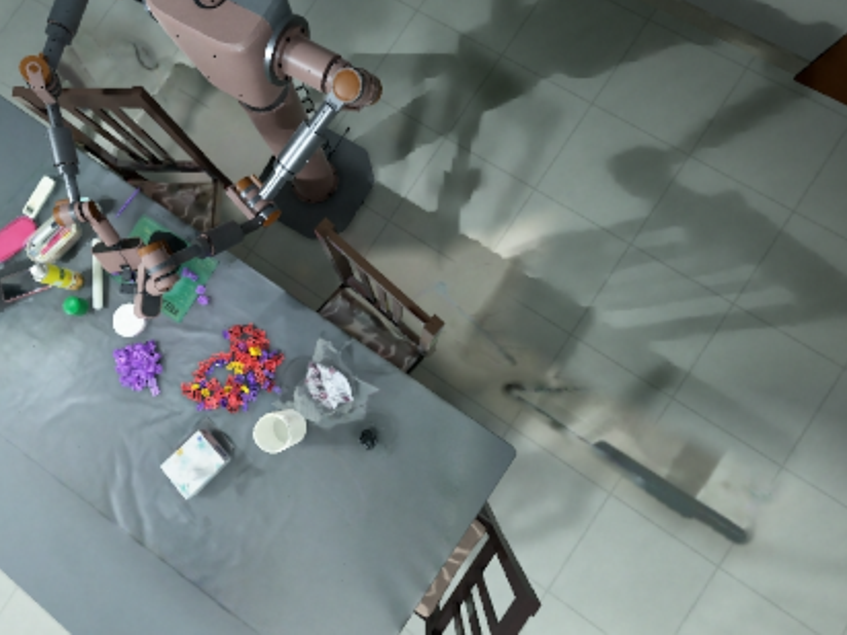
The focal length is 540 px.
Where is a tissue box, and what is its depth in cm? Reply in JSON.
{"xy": [200, 455], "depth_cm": 149.9}
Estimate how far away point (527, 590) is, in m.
1.186
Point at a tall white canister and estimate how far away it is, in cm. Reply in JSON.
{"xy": [278, 428], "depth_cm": 153.4}
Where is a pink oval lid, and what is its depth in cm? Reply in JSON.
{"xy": [13, 235], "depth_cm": 172.8}
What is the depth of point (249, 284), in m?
1.606
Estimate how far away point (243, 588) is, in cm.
149.0
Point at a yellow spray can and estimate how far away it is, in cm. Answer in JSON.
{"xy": [70, 278], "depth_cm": 160.8}
